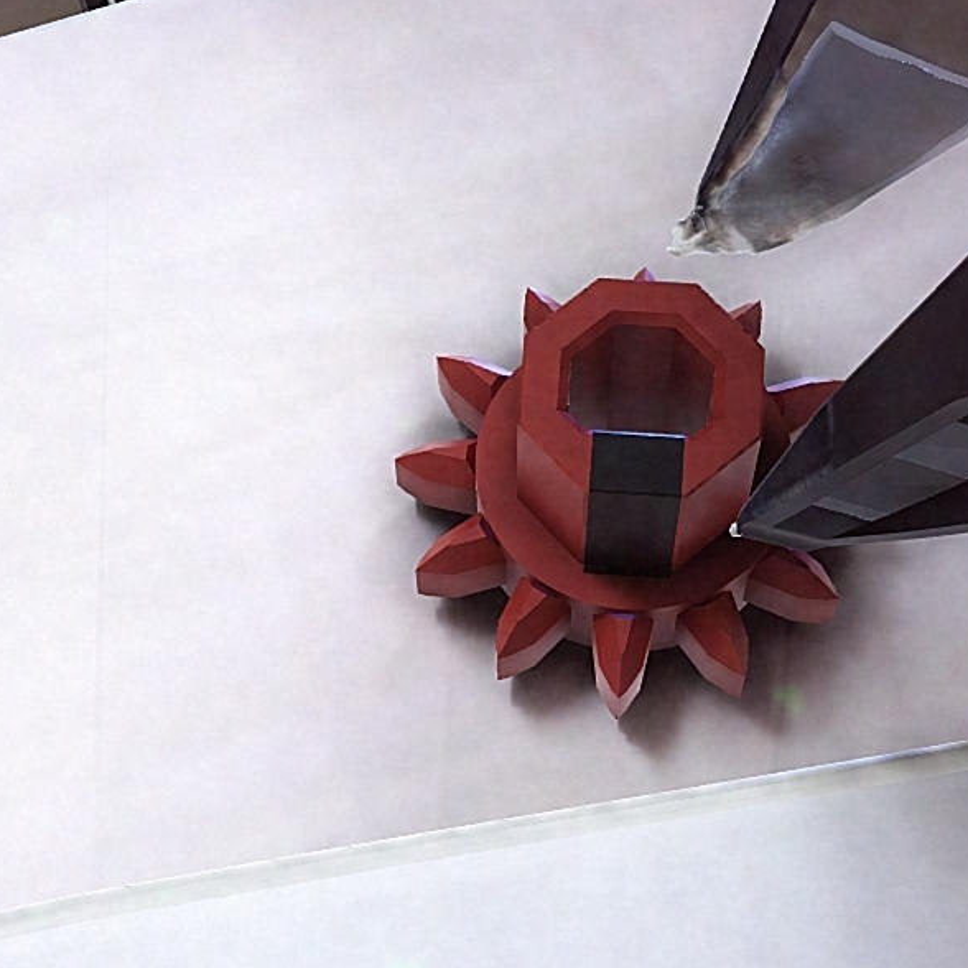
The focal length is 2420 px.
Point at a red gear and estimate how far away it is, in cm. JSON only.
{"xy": [682, 443], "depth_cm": 23.7}
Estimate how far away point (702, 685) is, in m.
0.26
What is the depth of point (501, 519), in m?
0.25
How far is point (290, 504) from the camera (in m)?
0.27
